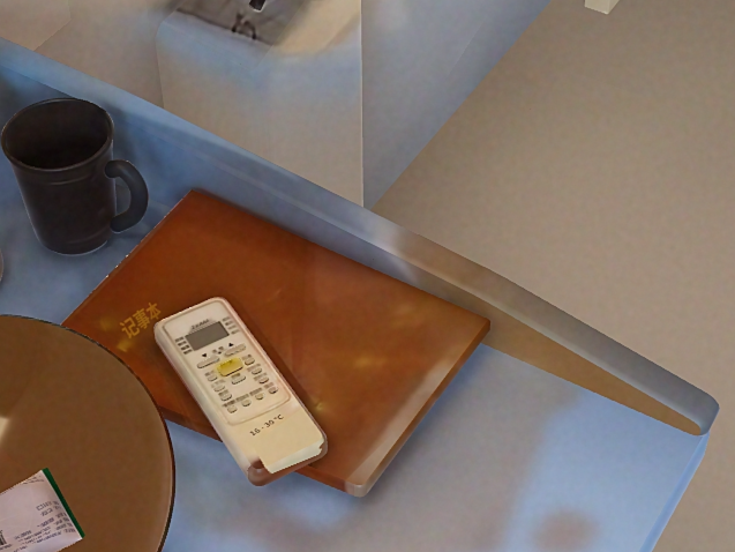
which farther the white remote control @ 274,415 or the point at 50,162 - the point at 50,162
the black mug @ 57,174 range from camera - 103.0 cm
the point at 28,129 depth estimate - 108.0 cm
measured depth of the point at 35,171 - 102.8 cm
the point at 315,445 z-depth - 92.5 cm
